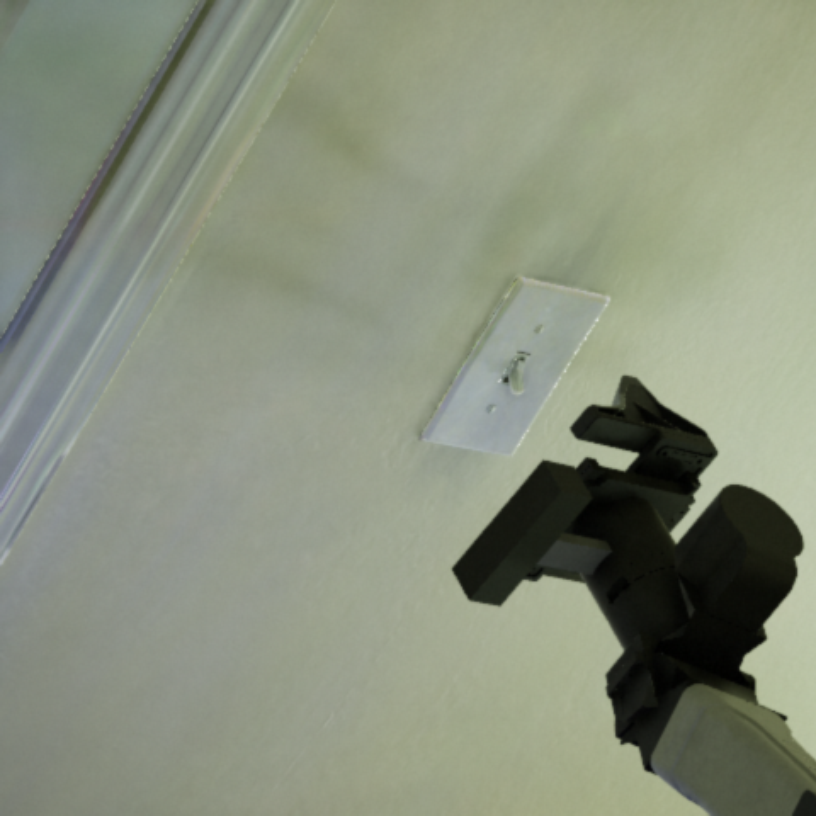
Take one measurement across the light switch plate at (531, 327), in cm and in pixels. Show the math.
Actual span ≈ 12.3 cm
Opposite edges: (463, 448), (564, 286)
Span in the image = √((564 - 463)² + (448 - 286)²) = 191 px
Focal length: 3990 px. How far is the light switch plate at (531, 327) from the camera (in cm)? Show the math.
Depth = focal length · actual span / span in the image = 3990 · 12.3 / 191 = 256.9 cm
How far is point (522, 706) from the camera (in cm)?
267.1
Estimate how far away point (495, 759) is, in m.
2.69
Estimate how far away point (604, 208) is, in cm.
240.7
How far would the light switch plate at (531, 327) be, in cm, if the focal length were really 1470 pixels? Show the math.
Depth = focal length · actual span / span in the image = 1470 · 12.3 / 191 = 94.7 cm
